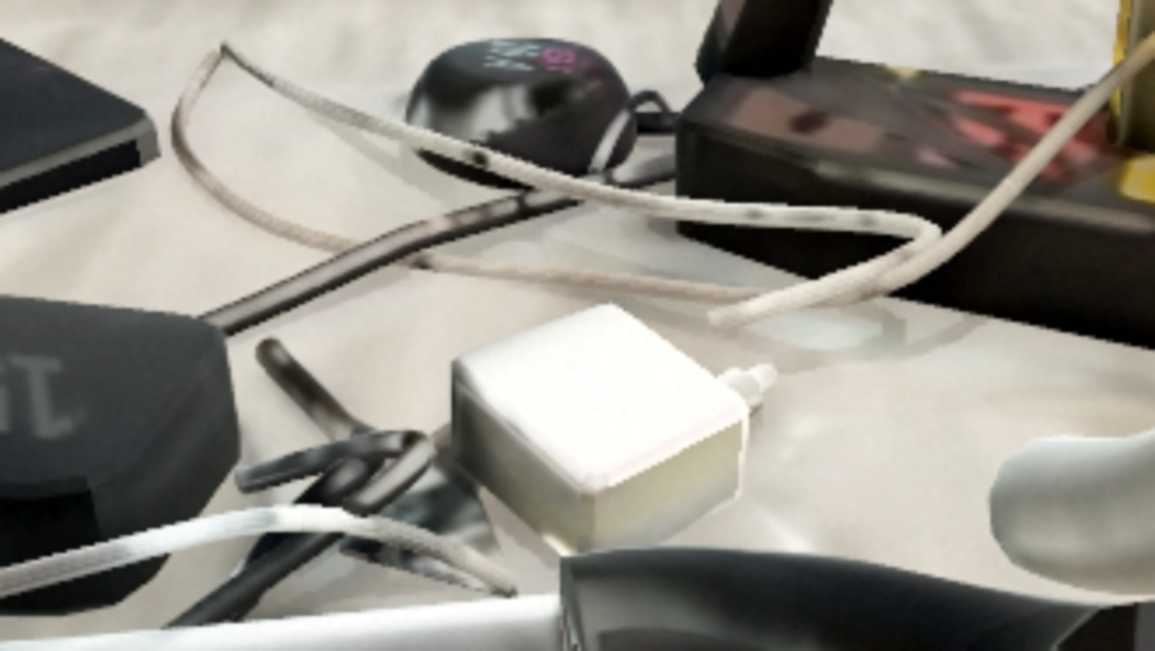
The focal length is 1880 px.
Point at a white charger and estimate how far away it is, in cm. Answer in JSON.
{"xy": [575, 414], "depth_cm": 35.3}
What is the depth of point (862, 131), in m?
0.446
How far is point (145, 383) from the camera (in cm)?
35.6
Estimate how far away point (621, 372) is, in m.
0.366
